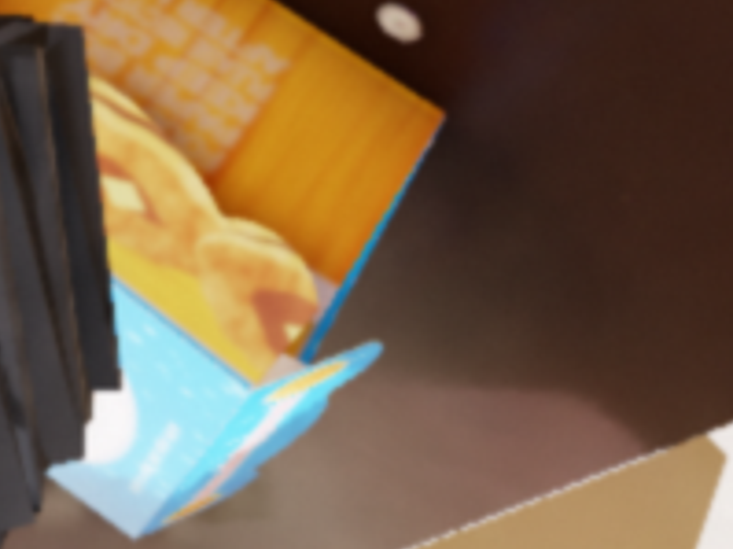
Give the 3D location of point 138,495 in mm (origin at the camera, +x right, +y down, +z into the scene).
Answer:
(-61, 61, 344)

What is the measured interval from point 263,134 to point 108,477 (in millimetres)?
129

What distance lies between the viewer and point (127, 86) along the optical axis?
10.16 inches

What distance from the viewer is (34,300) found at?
0.268ft

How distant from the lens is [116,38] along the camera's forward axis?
261 millimetres

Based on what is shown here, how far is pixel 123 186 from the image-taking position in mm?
244

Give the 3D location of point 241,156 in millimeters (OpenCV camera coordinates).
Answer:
(-25, -25, 260)

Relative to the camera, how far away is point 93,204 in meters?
0.09

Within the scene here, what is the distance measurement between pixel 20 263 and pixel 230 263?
0.16 metres

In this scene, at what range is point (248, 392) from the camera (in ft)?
0.79

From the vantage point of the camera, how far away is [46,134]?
0.263ft

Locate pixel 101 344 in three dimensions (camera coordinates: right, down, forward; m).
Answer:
(-0.019, 0.005, 0.091)

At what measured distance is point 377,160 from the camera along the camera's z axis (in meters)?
0.27

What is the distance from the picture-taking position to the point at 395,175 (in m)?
0.27
